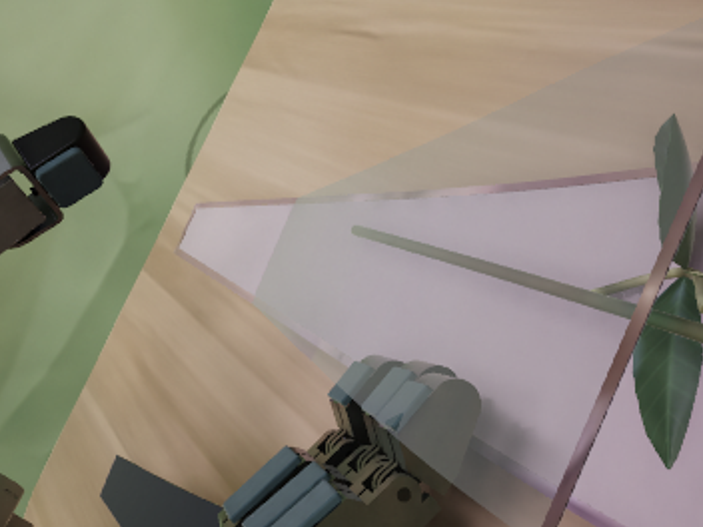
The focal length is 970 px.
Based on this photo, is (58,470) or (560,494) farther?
(58,470)

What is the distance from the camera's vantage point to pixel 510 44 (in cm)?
38.3

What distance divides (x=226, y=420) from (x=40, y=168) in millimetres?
159

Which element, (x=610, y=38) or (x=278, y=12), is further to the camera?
(x=278, y=12)

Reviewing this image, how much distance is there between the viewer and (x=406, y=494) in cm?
25.7

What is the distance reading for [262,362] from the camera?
17.57 inches

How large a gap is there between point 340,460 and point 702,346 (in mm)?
126

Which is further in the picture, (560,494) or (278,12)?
(278,12)

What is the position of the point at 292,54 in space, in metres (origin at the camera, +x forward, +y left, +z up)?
(0.555, 0.033, 0.118)

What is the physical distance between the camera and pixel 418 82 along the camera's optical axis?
1.410 ft

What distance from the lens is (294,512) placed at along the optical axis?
0.879 ft

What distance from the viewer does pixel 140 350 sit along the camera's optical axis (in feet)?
1.863

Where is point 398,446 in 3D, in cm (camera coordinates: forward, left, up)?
(26.1, -1.3, -5.0)

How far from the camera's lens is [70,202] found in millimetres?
362

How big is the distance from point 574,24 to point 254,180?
22.5cm

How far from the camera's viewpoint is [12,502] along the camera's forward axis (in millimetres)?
302

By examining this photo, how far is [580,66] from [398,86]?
0.117 meters

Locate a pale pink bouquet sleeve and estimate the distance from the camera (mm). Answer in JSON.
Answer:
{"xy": [504, 314], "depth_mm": 231}
